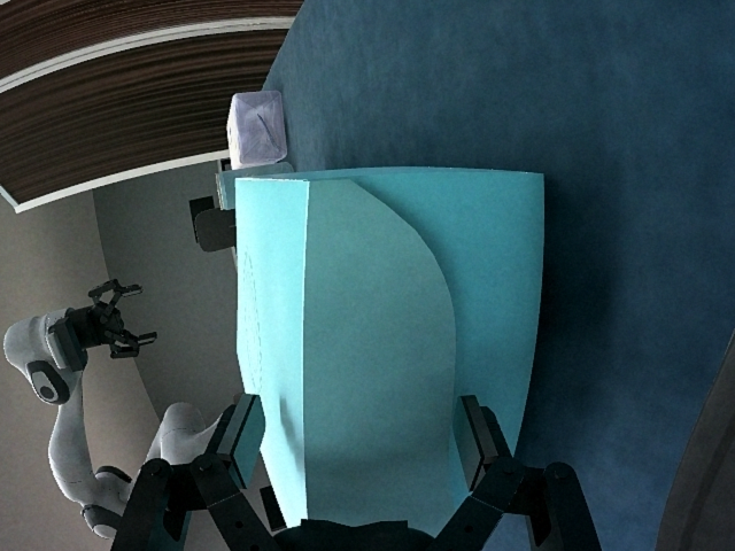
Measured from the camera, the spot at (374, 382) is 11.0 centimetres away.
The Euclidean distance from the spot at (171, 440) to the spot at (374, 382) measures 69.9 centimetres.
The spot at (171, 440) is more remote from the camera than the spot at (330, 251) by 49.2 centimetres.
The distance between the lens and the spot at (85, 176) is 95.7 centimetres.
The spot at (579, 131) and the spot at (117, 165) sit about 139.5 centimetres from each other.
